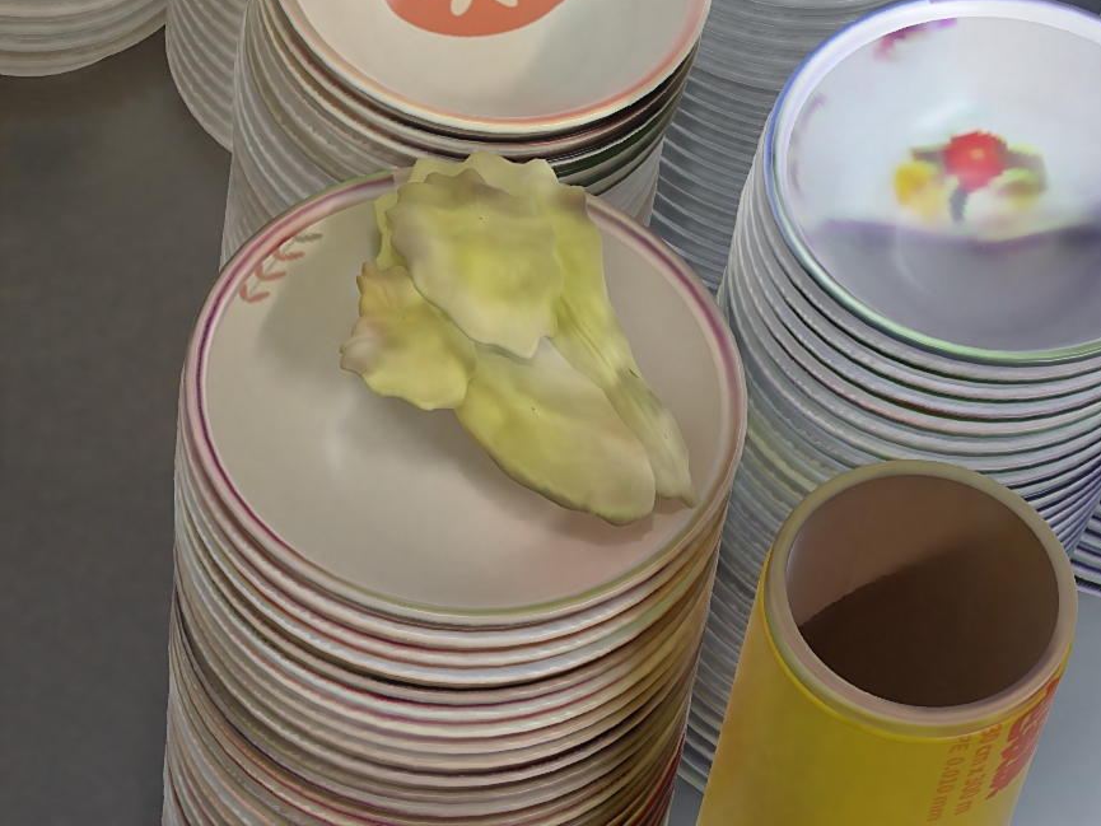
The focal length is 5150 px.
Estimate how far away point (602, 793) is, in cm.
149.2
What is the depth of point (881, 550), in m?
1.418
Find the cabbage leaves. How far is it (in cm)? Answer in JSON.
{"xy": [499, 298], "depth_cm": 142.1}
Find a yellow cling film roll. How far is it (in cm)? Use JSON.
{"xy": [923, 574], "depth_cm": 142.7}
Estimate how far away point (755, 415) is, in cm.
147.0
